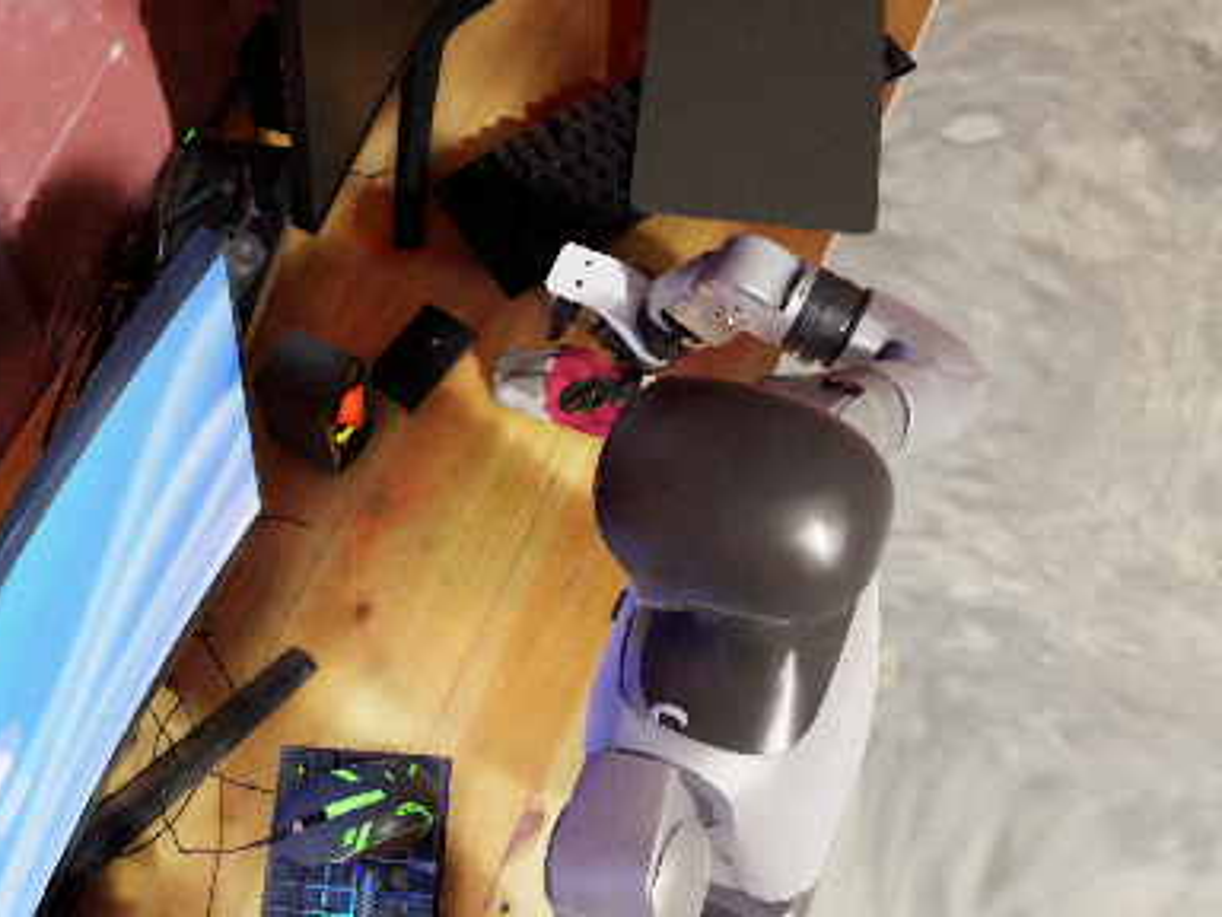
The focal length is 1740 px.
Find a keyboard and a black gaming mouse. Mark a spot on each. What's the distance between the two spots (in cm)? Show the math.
Keyboard: at (571, 160), depth ≈ 155.4 cm
Black gaming mouse: at (351, 829), depth ≈ 123.0 cm
Offset across the image ≈ 55.8 cm
Depth offset = 155.4 - 123.0 = 32.4 cm
Total distance = √(offset across the image² + depth offset²) = √(55.8² + 32.4²) = 64.5 cm
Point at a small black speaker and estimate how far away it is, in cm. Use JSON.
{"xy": [319, 412], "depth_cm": 136.7}
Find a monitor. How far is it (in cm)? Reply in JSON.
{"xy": [316, 49], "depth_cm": 128.1}
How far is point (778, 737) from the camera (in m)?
0.939
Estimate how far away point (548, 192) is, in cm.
154.9
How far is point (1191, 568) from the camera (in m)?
2.132
